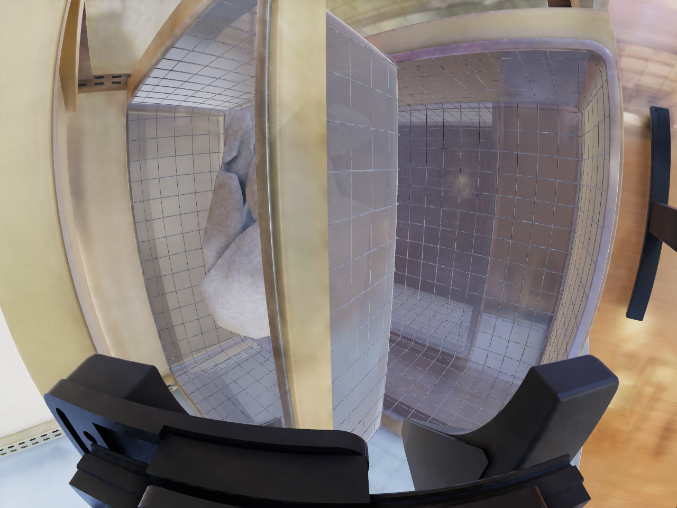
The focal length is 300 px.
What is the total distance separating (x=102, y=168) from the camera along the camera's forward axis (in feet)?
1.303

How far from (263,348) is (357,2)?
739 mm

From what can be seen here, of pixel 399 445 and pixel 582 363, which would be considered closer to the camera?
pixel 582 363

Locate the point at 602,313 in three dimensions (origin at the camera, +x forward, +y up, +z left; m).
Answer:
(0.674, -0.185, -0.829)

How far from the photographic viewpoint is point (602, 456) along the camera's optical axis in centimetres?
66.7

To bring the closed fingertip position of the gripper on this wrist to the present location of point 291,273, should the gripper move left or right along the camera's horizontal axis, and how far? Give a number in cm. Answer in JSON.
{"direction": "left", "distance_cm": 2.6}

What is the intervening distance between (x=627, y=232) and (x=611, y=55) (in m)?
0.750

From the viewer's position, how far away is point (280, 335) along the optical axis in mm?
165

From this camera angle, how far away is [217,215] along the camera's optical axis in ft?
1.033

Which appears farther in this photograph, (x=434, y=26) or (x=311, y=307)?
(x=434, y=26)

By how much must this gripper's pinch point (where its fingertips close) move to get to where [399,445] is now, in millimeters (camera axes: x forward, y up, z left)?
(325, -260, -109)

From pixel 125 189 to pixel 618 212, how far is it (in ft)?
2.258

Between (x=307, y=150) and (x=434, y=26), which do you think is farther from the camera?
(x=434, y=26)

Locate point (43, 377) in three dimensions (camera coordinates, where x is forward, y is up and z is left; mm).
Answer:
(67, -46, 111)

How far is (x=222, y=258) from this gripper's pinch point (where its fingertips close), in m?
0.227

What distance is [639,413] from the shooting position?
0.569 metres

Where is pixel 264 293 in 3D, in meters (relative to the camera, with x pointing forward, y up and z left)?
(0.309, -0.041, 0.078)

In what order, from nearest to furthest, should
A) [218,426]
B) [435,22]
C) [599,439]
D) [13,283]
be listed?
[218,426] → [13,283] → [435,22] → [599,439]

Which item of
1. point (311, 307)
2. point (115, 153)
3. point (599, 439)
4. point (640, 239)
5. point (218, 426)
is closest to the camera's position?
point (218, 426)

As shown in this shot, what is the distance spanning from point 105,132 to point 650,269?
1.283 meters

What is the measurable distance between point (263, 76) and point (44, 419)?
29.08 inches

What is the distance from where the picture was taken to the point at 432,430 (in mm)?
95

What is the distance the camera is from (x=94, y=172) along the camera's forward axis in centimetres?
38.7

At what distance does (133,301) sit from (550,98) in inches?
30.71

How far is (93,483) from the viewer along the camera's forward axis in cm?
2.5

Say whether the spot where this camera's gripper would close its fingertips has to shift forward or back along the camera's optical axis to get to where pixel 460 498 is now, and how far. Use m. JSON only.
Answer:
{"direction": "back", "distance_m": 0.111}

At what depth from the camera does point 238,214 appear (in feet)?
1.014
